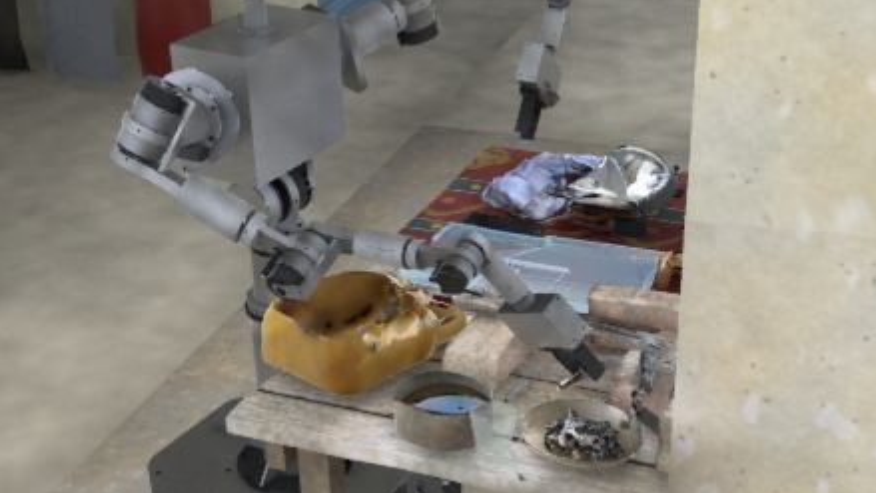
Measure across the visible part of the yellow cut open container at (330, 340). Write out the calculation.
Actual size ≈ 29.9 cm
Endpoints: (276, 367), (424, 295)
Size in the image = √((424 − 276)² + (367 − 295)²) = 165 px
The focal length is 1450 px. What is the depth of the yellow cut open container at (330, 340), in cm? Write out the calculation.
Depth = focal length × actual size ÷ size in the image = 1450 × 29.9 ÷ 165 = 262.8 cm
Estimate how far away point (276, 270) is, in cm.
230.2
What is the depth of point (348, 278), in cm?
265.6
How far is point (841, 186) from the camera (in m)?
1.570
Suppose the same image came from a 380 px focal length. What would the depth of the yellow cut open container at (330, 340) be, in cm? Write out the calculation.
Depth = focal length × actual size ÷ size in the image = 380 × 29.9 ÷ 165 = 68.9 cm
